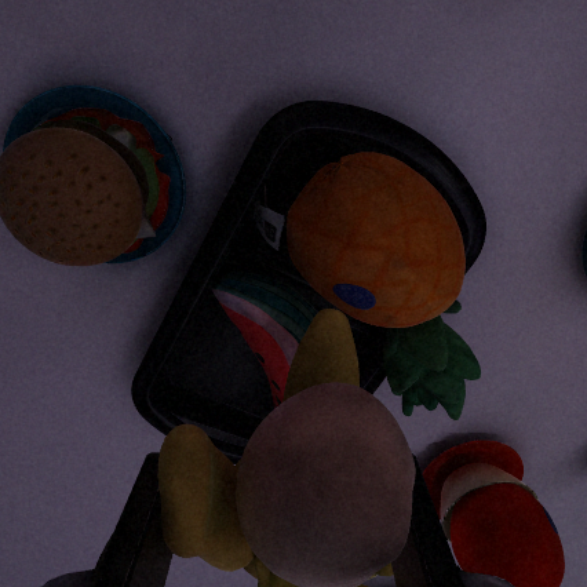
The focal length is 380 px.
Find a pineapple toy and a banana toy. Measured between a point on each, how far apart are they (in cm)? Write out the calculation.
Pineapple toy: at (411, 247), depth: about 17.0 cm
Banana toy: at (336, 460), depth: about 7.0 cm
Gap across the image: about 6.5 cm
Depth gap = 17.0 - 7.0 = 10.0 cm
Distance = sqrt(gap across the image^2 + depth gap^2) = sqrt(6.5^2 + 10.0^2) = 11.9 cm
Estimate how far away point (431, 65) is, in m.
0.221
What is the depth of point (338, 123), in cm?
19.9
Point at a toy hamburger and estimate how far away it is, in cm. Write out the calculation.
Position in the image: (51, 188)
Edge pixels: (53, 118), (113, 259)
Apparent size = sqrt((113 - 53)^2 + (259 - 118)^2) = 153 px
Actual size: about 7.0 cm
Distance from the camera = focal length * actual size / apparent size = 380 * 7.0 / 153 = 17.4 cm
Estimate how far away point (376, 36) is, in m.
0.213
